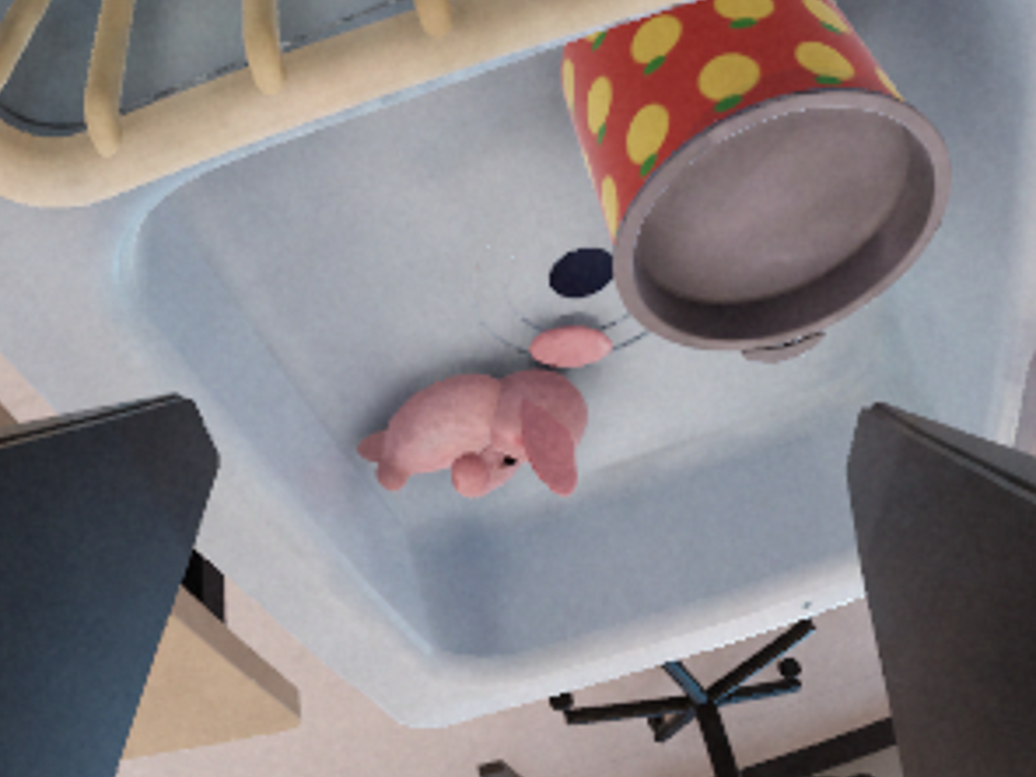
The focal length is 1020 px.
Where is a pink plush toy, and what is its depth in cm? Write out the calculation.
Position in the image: (505, 411)
Opposite edges: (472, 374), (472, 497)
Size in pixels = 497 − 374 = 123 px
Real size ≈ 3.4 cm
Distance = focal length × real size ÷ size in pixels = 1020 × 3.4 ÷ 123 = 28.2 cm
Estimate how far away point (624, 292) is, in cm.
18.3
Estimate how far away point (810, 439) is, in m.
0.328
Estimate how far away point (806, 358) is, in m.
0.312
